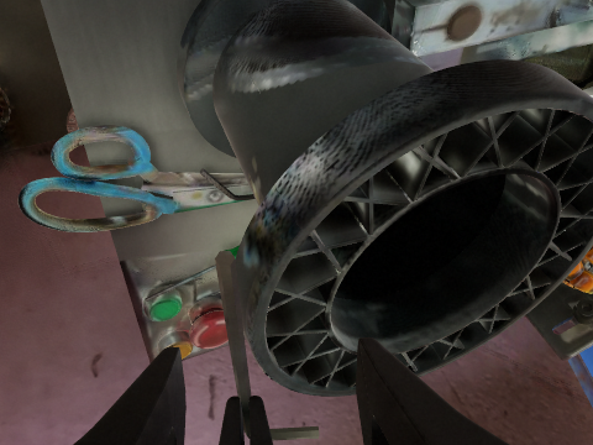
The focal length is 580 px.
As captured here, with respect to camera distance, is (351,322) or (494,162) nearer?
(494,162)

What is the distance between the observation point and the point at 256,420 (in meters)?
0.150

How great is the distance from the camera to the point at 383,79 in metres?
0.230

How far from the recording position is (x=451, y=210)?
0.290m

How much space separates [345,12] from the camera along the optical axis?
0.278m

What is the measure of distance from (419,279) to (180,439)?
196mm

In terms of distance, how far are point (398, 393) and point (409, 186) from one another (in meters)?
0.113

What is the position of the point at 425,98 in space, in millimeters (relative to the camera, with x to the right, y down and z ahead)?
(39, -38, 176)

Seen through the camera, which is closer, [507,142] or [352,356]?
[507,142]

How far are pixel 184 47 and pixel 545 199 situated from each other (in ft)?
0.625

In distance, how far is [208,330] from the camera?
45.6cm

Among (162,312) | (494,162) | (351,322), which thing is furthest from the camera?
(162,312)

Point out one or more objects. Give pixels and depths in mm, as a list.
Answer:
- black round spool (458, 173): 194 mm
- blue handled scissors (84, 179): 338 mm
- green button (171, 309): 445 mm

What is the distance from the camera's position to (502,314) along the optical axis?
28.5 centimetres

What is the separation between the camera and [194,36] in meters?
0.292

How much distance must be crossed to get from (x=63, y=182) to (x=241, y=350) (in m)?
0.245

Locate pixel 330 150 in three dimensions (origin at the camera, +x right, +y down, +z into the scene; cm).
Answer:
(1.0, -2.2, 17.9)

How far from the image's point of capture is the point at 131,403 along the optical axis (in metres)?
0.086
